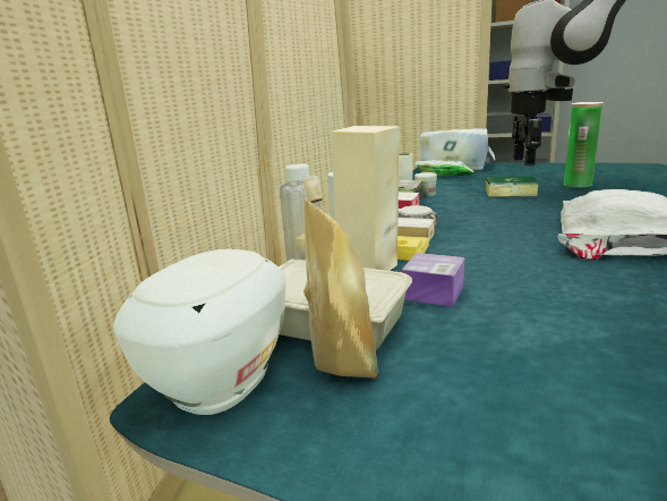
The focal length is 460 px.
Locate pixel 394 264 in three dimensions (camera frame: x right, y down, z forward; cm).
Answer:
(9.7, 2.3, 73.9)

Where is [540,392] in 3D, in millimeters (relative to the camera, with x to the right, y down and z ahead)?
(192, 132, 433)

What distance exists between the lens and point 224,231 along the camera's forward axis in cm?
134.9

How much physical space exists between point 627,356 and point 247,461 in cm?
39.0

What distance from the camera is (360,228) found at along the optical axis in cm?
67.4

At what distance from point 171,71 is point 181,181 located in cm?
26.7

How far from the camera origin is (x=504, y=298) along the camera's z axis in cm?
61.5

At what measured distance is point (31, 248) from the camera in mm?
283

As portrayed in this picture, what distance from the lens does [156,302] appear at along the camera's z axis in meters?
0.381

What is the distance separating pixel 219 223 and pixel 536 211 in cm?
83.0

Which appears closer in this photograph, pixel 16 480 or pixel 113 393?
pixel 16 480

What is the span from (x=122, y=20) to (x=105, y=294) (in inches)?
23.35

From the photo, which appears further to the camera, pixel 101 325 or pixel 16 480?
pixel 101 325

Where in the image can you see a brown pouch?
(343,355)

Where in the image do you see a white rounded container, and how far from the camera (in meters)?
(237,300), 0.399 meters

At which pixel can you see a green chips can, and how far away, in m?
(584,150), 1.112 m

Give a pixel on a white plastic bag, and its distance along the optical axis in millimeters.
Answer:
(657, 215), 719 millimeters

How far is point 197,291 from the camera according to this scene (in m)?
0.390

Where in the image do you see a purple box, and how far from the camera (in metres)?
(445, 272), 0.596 metres

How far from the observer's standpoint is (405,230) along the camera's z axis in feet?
2.757

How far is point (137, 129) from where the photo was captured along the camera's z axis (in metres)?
1.062

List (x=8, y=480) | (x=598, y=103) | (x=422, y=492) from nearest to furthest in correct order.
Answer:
(x=422, y=492), (x=8, y=480), (x=598, y=103)
